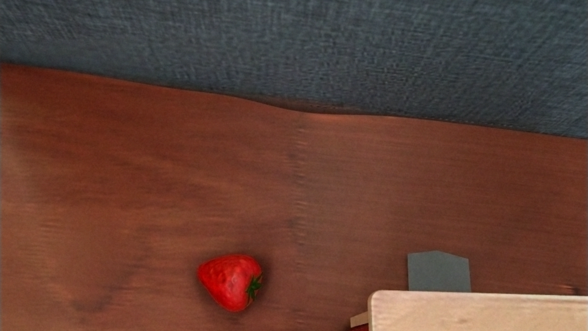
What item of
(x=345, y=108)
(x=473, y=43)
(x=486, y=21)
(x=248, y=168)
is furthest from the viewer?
(x=345, y=108)

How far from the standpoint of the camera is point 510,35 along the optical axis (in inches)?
12.16

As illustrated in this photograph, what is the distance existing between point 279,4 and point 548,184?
11.34 inches

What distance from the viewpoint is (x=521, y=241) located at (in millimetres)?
377

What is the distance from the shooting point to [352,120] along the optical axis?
41.0 centimetres

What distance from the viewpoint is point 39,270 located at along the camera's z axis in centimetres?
33.8

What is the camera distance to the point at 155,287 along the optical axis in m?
0.340

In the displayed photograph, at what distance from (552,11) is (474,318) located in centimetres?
19.9

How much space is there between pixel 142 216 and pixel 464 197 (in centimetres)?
27.5

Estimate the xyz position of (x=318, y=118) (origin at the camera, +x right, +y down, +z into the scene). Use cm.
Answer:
(2.3, -4.4, 40.8)

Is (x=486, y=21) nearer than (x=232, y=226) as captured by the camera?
Yes

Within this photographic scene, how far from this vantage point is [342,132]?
1.327ft

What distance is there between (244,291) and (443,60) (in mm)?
227

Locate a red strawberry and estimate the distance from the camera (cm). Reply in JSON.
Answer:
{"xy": [229, 277], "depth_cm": 30.6}

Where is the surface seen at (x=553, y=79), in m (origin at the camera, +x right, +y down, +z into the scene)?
(0.204, -0.068, 0.349)

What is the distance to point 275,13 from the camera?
12.25 inches

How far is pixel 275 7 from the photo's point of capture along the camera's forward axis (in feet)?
1.004

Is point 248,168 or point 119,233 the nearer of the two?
point 119,233
